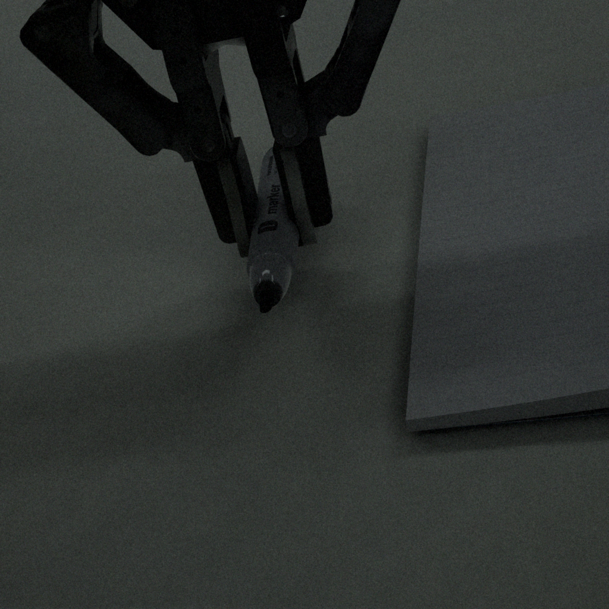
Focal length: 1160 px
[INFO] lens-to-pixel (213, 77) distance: 38.2 cm.
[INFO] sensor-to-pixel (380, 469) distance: 30.6 cm.
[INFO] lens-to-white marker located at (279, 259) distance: 37.4 cm.
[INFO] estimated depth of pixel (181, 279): 43.4 cm.
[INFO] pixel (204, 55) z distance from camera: 37.4 cm.
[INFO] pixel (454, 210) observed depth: 41.4 cm.
